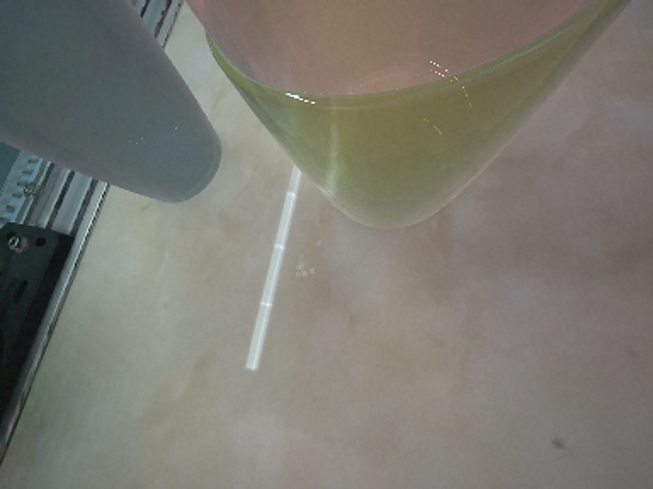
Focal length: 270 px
Compute the depth of the green cup at 388,185 in camera coordinates. Use m. Tell me briefly.
Answer:
Maybe 0.070 m.
What's the camera depth reading for the surface at 56,471 in m? Tell me briefly.
Answer:
Roughly 0.129 m from the viewpoint.
Measure the straight-line distance from the green cup at 388,185 to the surface at 56,471. Use m. Tell me briefly.
Answer:
About 0.219 m apart.
How much more depth does the surface at 628,140 have than the surface at 534,484 in m? Tell me briefly.
Answer:
That's about 0.024 m.
Depth reading at the surface at 284,435 in m? Tell me briefly.
Answer:
Close to 0.114 m.
Give me the depth of the surface at 286,418. Use m. Tell me briefly.
Answer:
Around 0.116 m.
What depth would a depth sensor at the camera report for the surface at 276,291 in m? Tell me briefly.
Answer:
0.133 m, roughly.
